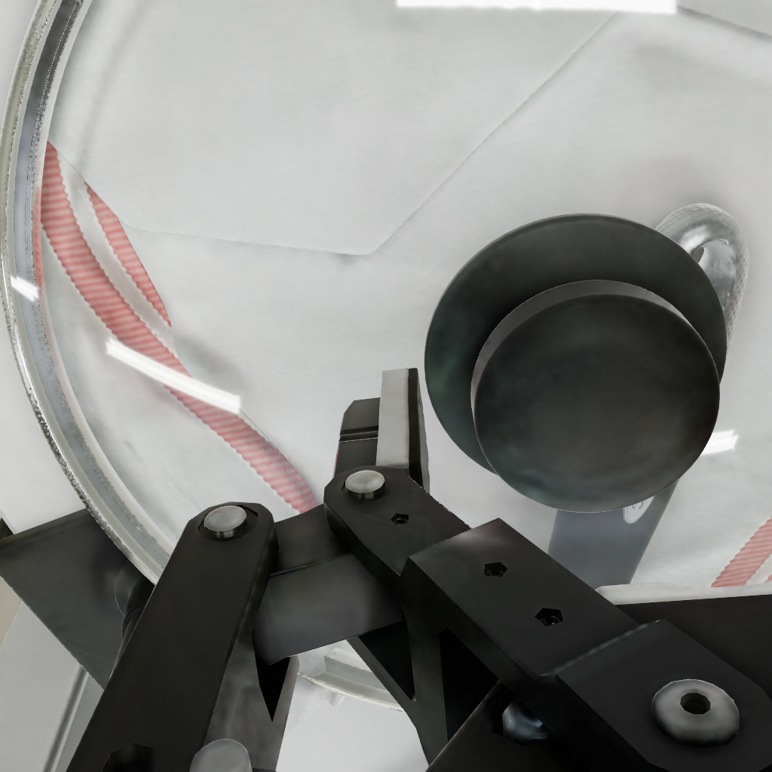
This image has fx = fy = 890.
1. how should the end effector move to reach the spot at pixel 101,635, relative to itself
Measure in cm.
Left: 13.2 cm, down: 12.3 cm, forward: 6.9 cm.
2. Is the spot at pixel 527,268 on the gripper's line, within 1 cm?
No.
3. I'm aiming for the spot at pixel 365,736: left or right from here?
Left.
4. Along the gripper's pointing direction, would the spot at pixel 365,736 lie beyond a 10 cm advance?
No.
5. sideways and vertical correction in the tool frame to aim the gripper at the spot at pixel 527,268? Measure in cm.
Left: 1.4 cm, up: 2.0 cm.
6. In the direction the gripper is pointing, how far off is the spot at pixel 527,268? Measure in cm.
0.7 cm.
